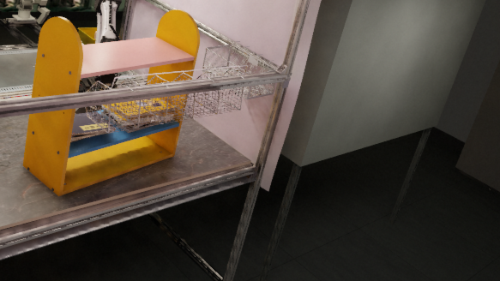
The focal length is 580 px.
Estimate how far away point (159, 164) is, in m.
2.10
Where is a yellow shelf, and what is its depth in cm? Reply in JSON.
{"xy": [63, 43], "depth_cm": 168.4}
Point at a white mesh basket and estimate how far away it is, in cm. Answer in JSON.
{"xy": [254, 59], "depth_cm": 226.7}
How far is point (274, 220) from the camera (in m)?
3.32
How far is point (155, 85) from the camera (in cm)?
176.3
